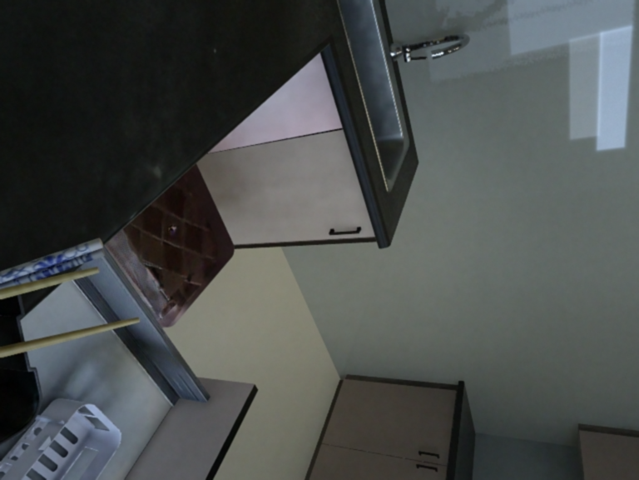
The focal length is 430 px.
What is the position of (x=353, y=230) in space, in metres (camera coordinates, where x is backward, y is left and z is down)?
(-1.448, -0.112, -0.032)

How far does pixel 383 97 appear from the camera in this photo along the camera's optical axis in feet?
5.089

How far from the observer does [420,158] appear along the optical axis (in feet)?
5.937

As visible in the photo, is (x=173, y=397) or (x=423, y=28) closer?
(x=173, y=397)

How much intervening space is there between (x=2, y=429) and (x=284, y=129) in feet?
3.660

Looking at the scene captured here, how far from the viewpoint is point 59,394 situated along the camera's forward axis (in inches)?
24.59

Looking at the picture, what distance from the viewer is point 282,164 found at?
4.525 feet

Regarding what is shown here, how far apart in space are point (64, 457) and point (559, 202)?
1.779 m

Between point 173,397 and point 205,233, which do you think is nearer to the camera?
point 173,397

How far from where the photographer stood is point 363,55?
1.484 meters

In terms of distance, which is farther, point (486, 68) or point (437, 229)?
point (437, 229)

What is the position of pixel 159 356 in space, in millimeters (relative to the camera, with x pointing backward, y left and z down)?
(-743, 274, 198)

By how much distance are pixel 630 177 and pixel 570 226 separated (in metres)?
0.277

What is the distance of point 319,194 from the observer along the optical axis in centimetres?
140.4

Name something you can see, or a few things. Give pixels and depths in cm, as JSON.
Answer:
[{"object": "slotted plastic tray", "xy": [52, 421], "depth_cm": 56.6}]

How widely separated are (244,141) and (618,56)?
3.975ft

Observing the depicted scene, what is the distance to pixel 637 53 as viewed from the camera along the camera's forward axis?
135.0 centimetres

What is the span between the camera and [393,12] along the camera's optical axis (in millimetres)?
1506
